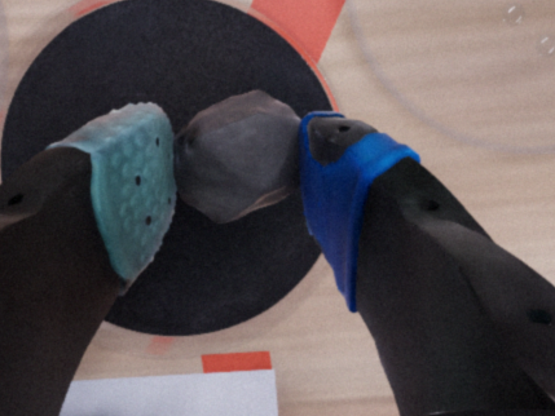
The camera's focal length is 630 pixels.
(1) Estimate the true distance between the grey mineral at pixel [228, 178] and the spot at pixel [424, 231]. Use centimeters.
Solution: Around 4.4 centimeters, point to point.
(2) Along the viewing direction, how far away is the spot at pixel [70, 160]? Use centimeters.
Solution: Depth: 8.7 centimeters.
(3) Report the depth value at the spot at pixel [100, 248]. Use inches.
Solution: Depth: 3.9 inches.
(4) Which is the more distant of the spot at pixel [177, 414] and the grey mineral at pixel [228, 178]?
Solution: Probably the spot at pixel [177, 414].
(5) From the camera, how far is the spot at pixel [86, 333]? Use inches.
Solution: About 3.9 inches from the camera.
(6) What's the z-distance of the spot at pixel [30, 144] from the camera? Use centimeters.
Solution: It's roughly 15.5 centimeters from the lens.
